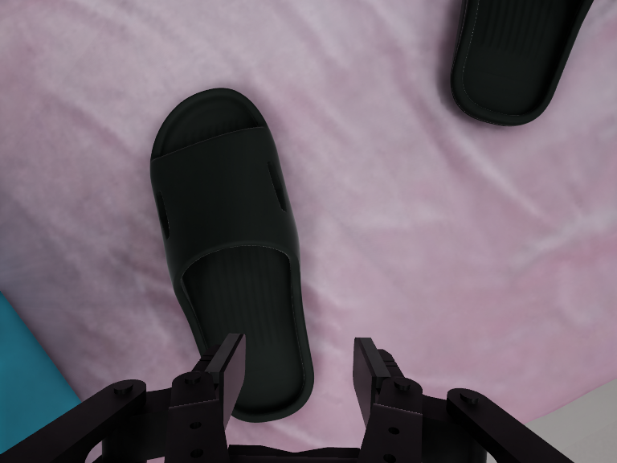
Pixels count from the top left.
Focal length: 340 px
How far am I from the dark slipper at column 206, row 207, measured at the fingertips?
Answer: 5.2 inches.
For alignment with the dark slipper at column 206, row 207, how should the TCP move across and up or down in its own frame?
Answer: Left by 2.6 inches, then up by 2.6 inches.
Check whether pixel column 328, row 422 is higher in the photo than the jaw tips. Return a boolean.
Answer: False.
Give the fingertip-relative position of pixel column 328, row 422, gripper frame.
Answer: Right by 0.9 inches, then down by 4.9 inches, then forward by 5.6 inches.
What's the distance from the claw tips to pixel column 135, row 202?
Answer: 9.0 inches.
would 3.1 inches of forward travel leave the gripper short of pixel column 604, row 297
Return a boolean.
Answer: True
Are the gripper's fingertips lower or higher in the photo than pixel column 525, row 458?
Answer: Higher.
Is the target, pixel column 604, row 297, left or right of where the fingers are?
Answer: Right.
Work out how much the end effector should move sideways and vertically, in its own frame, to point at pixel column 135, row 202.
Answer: Left by 5.8 inches, then up by 2.7 inches.
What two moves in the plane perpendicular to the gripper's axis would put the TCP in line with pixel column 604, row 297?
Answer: Right by 10.4 inches, then down by 0.5 inches.
